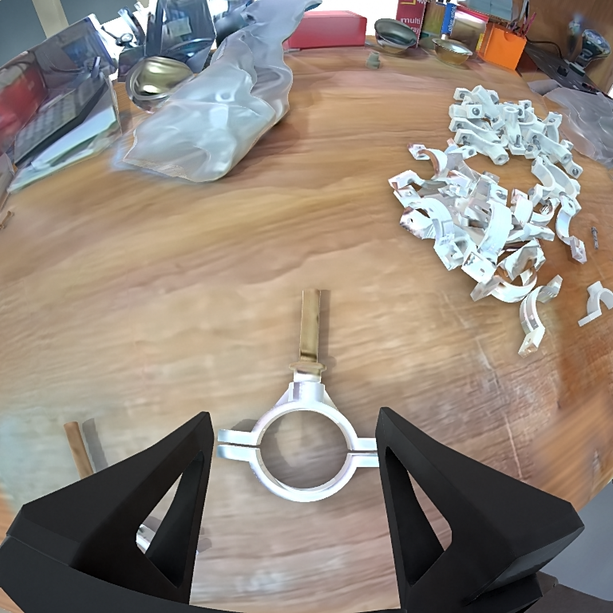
what is distance of the white plastic clamp at pixel (603, 294) to the camera
Answer in inches. Reply in plain English.
Along the camera's viewing axis, the white plastic clamp at pixel (603, 294) is 8.2 inches out.

what is distance of the loose clamp at pixel (480, 212) to the camera
Answer in inches. Reply in plain English.
Along the camera's viewing axis, the loose clamp at pixel (480, 212) is 8.0 inches out.

what is distance of the white metal clamp at pixel (305, 396) to the camera
Answer in inches. Reply in plain English.
Along the camera's viewing axis, the white metal clamp at pixel (305, 396) is 6.6 inches out.

what is distance of pixel (303, 330) to the camera
Answer in inches. Reply in plain English.
Along the camera's viewing axis, pixel (303, 330) is 7.4 inches out.

